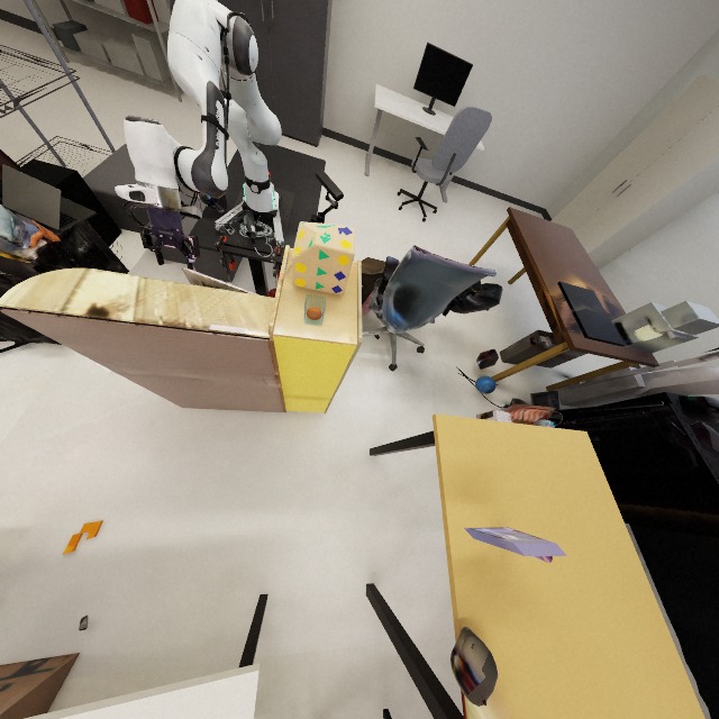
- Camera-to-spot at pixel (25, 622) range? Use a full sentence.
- From the look of it, the spot at pixel (25, 622) is 90.5 cm from the camera.
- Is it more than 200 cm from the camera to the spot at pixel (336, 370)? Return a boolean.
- false
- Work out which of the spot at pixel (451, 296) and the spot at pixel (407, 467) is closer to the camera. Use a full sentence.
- Of the spot at pixel (451, 296) and the spot at pixel (407, 467), the shallower in depth is the spot at pixel (451, 296).
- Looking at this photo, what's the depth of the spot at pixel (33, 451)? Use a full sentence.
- Measured from the camera, the spot at pixel (33, 451) is 112.9 cm away.
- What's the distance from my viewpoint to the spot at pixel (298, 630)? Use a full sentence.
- The spot at pixel (298, 630) has a depth from the camera of 108.6 cm.
